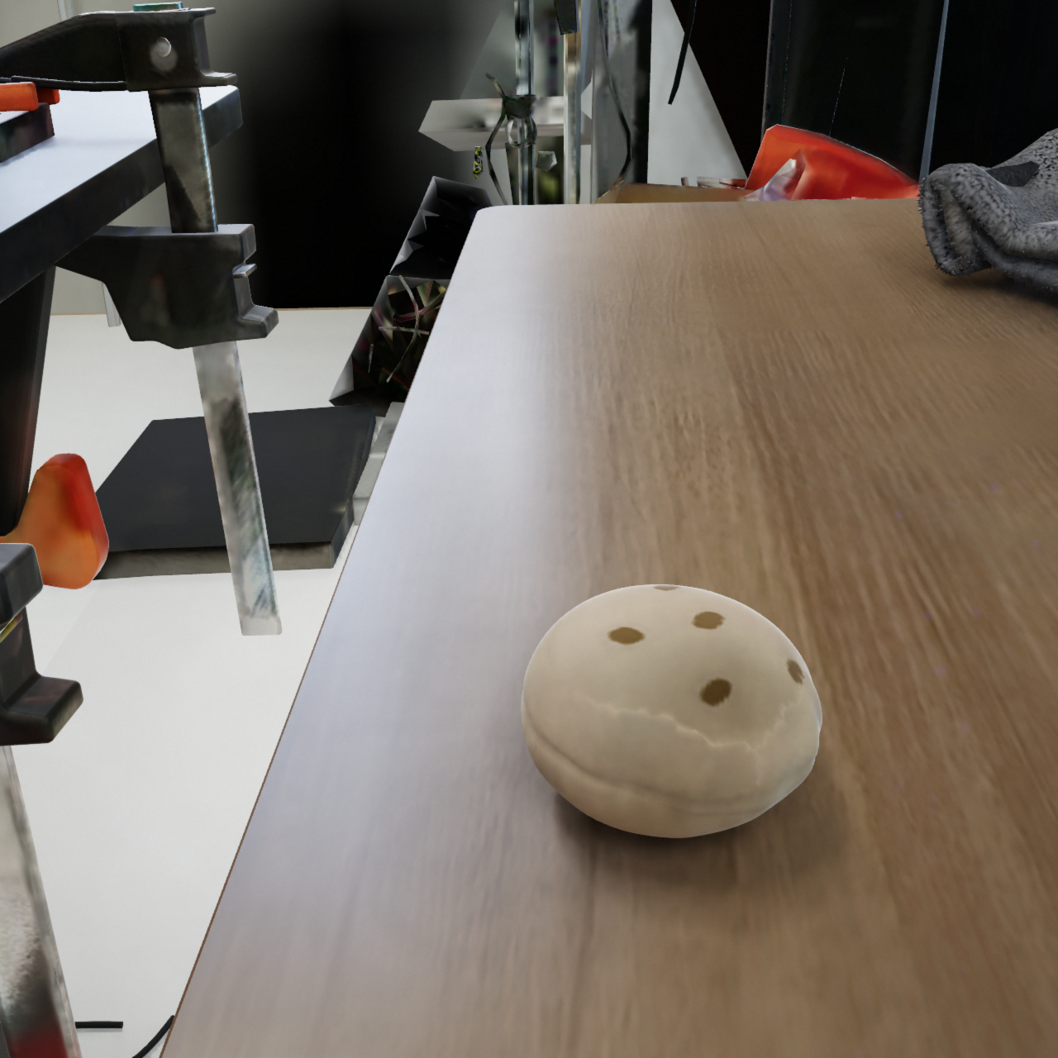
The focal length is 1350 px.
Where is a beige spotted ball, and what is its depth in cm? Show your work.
Position in the image: (643, 716)
Edges: (522, 690), (819, 732)
Size in pixels = √((819 − 522)² + (732 − 690)²) = 300 px
Real size ≈ 4.7 cm
Distance = focal length × real size ÷ size in pixels = 1350 × 4.7 ÷ 300 = 21.1 cm
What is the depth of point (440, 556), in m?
0.33
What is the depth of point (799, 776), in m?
0.21
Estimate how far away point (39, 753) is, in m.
1.51
